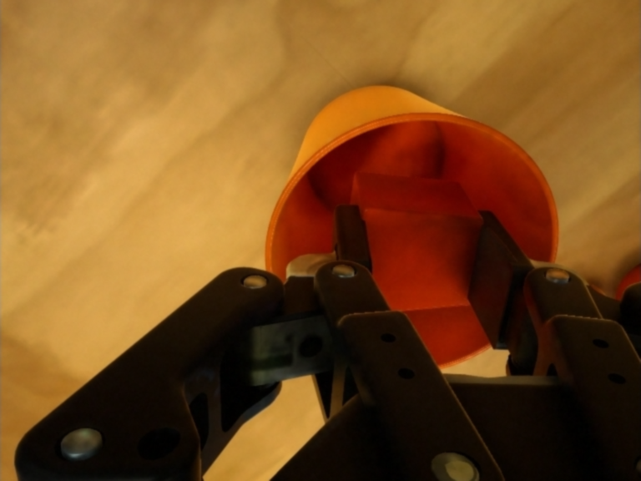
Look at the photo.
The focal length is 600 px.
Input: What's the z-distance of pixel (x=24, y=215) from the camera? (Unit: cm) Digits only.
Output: 23.8
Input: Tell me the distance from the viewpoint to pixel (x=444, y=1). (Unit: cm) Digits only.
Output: 20.9
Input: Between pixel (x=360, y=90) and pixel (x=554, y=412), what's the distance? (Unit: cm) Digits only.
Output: 14.4
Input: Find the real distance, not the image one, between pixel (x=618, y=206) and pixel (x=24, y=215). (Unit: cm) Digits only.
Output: 24.2
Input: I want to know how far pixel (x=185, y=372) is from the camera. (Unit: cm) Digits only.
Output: 9.2
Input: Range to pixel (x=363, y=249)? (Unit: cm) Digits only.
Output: 13.7
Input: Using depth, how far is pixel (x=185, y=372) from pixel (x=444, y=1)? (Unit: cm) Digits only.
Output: 16.9
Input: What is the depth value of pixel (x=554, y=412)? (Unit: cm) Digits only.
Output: 9.0
